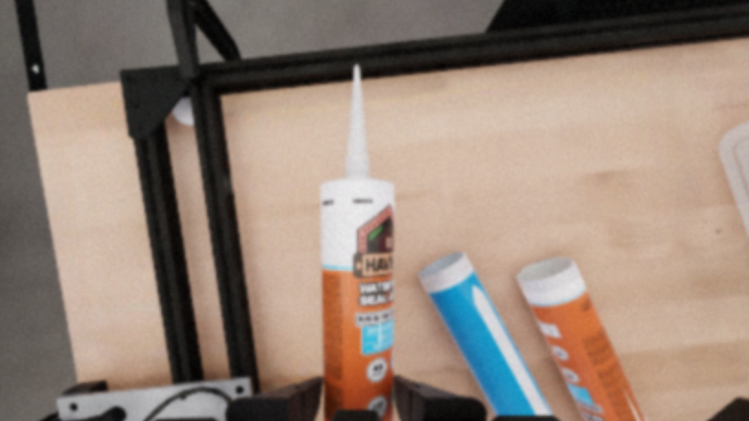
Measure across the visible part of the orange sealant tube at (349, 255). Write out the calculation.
Real span ≈ 4.4 cm
Endpoints: (322, 255), (393, 255)
Span in the image = 393 − 322 = 71 px
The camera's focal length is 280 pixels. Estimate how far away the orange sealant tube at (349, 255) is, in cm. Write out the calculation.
Distance = focal length × real span ÷ span in the image = 280 × 4.4 ÷ 71 = 17.4 cm
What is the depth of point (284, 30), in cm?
106.7
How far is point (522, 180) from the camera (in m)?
0.278
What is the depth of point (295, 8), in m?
1.062
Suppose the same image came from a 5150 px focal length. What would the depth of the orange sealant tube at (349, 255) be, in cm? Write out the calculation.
Distance = focal length × real span ÷ span in the image = 5150 × 4.4 ÷ 71 = 319.2 cm
